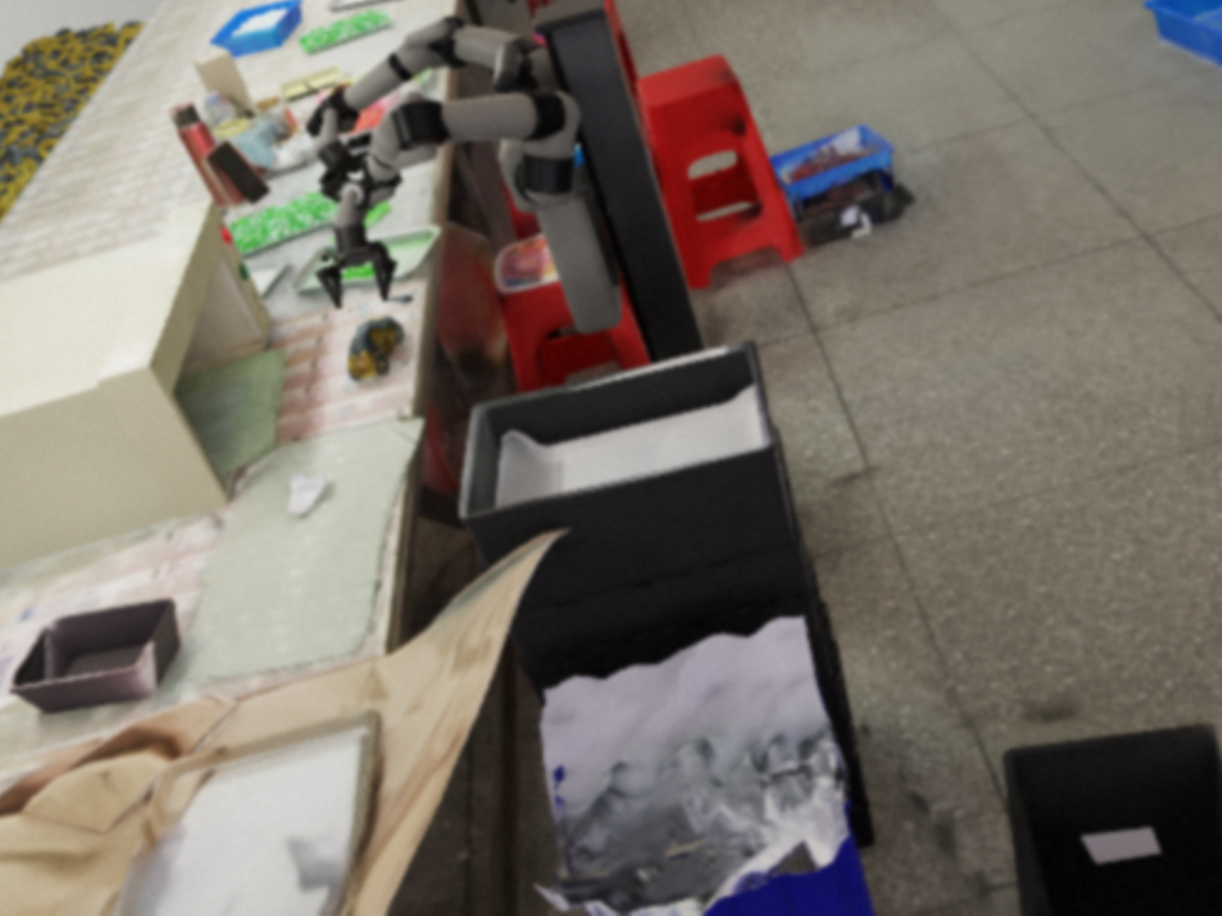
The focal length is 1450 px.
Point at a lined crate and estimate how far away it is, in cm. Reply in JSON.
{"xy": [734, 736], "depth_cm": 188.8}
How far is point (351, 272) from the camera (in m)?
3.048
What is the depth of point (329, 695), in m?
1.913
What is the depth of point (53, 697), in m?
2.008
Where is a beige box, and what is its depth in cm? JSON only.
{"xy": [95, 406], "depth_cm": 228.0}
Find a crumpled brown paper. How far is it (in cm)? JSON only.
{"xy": [129, 754], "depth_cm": 186.5}
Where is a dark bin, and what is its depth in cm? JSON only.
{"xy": [129, 655], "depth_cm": 210.3}
